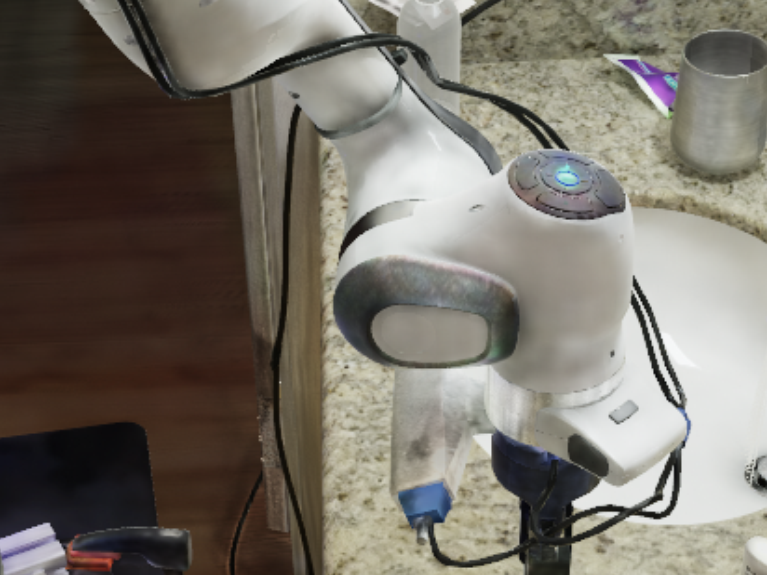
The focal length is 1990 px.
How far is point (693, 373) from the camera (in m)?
1.83
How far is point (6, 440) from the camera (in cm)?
177.5
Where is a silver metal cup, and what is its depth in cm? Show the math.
Position in the image: (700, 129)
Endpoints: (714, 174), (728, 30)
Apparent span = √((728 − 714)² + (174 − 30)²) = 145 px
Physical span ≈ 12.8 cm
Depth = focal length × physical span ÷ apparent span = 1990 × 12.8 ÷ 145 = 175.7 cm
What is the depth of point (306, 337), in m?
2.22
